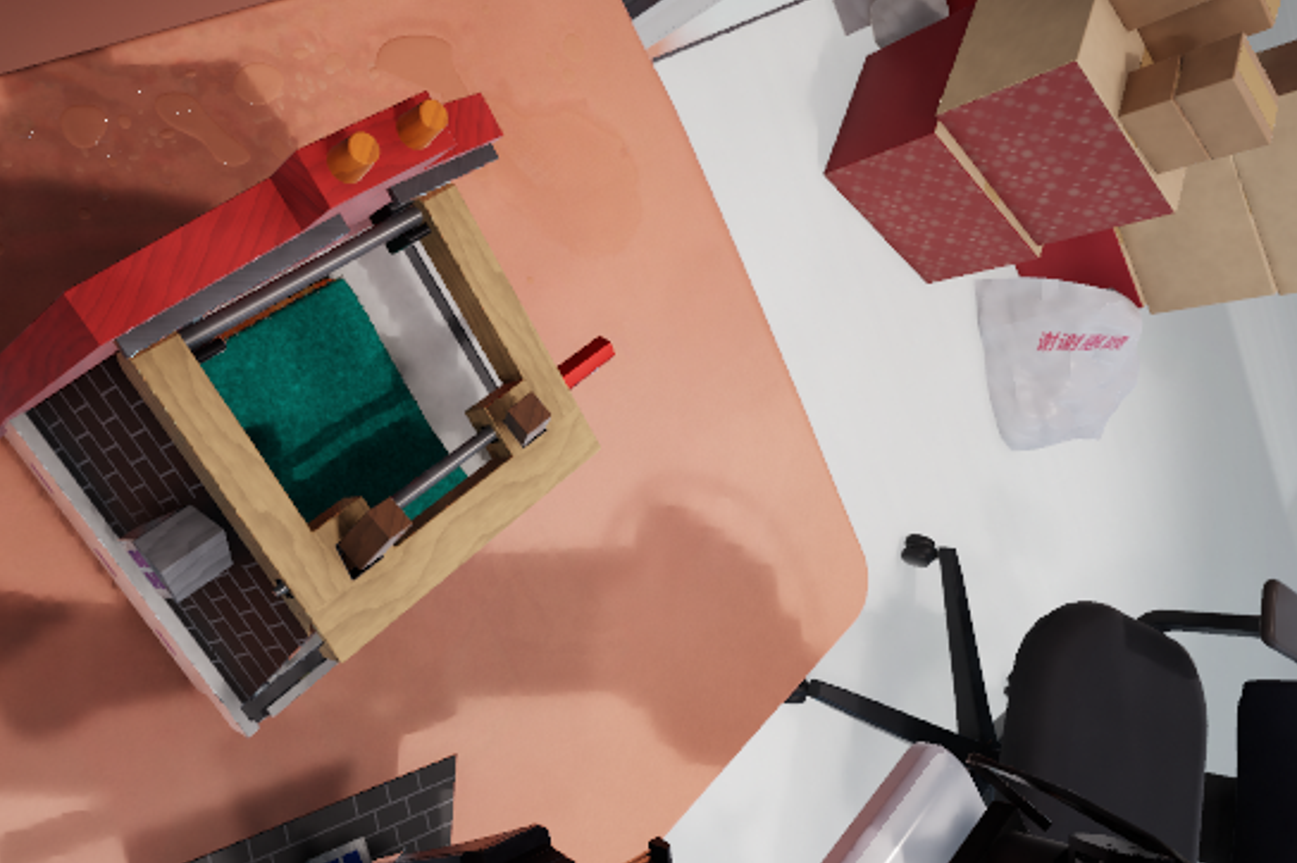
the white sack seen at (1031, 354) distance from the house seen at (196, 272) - 7 ft
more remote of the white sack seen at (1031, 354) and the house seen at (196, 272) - the white sack
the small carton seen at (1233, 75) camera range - 4 ft
